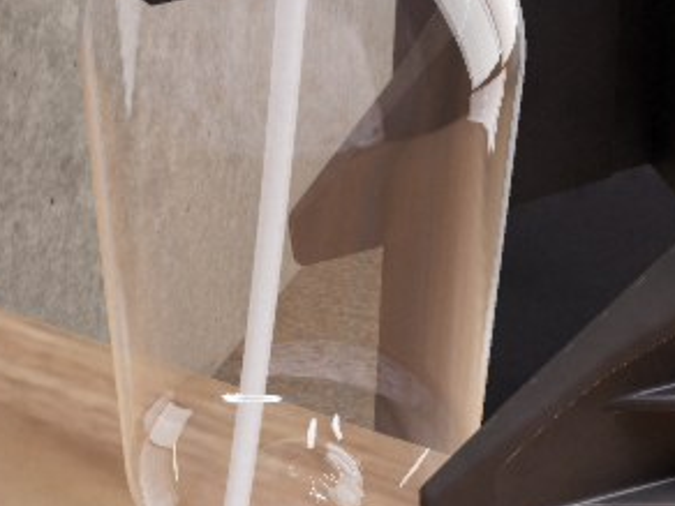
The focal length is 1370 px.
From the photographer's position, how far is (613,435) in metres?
0.205

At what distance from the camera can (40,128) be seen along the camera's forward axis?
3.568 ft

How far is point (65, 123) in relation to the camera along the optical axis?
44.04 inches

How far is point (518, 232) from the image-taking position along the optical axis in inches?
18.32

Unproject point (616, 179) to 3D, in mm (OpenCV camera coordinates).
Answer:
(90, -24, 438)

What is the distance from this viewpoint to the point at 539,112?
10.61 inches

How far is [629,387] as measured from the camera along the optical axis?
0.655ft

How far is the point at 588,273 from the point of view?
0.464m

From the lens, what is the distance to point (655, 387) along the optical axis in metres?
0.201

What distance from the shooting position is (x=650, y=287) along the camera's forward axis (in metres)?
0.190
